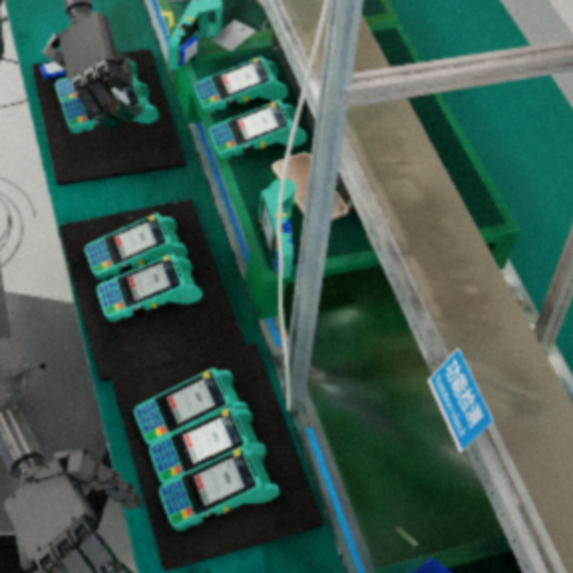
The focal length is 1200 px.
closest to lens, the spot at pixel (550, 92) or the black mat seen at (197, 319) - the black mat seen at (197, 319)
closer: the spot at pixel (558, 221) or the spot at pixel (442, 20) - the spot at pixel (558, 221)
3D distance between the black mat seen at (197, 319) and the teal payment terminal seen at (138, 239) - 0.18 m
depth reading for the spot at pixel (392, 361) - 2.10 m
